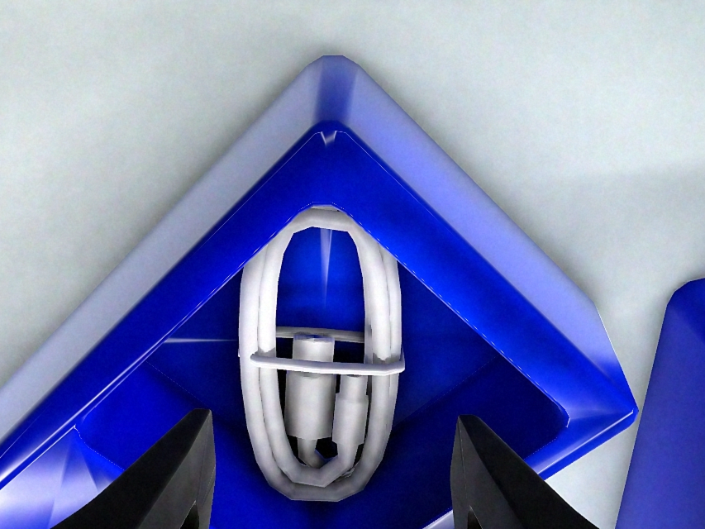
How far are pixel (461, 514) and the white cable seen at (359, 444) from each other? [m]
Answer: 0.044
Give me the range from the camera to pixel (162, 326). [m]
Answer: 0.113
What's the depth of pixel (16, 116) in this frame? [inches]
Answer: 5.1
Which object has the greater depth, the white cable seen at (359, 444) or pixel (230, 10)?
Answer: white cable seen at (359, 444)
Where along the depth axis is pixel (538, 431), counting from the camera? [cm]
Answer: 12.9
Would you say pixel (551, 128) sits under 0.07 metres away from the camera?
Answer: nope
